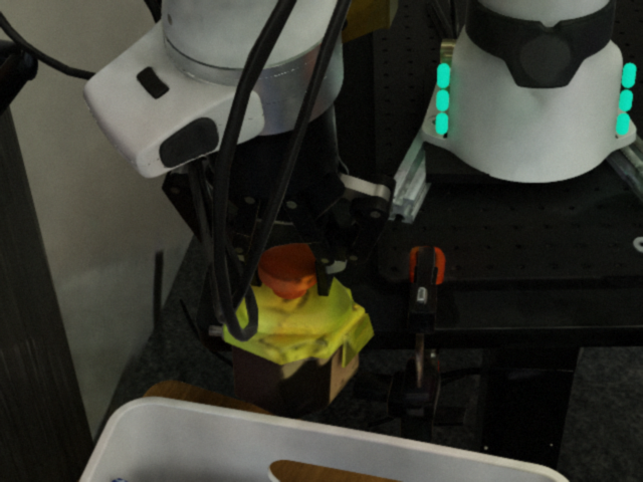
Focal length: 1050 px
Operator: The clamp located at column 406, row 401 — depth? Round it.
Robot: roughly 81 centimeters
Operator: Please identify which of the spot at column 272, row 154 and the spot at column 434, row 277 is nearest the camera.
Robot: the spot at column 272, row 154
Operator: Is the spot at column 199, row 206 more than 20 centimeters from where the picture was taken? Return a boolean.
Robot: true
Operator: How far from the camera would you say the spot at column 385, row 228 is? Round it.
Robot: roughly 88 centimeters
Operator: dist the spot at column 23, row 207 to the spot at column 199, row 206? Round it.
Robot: roughly 47 centimeters
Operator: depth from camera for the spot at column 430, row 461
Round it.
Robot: roughly 64 centimeters
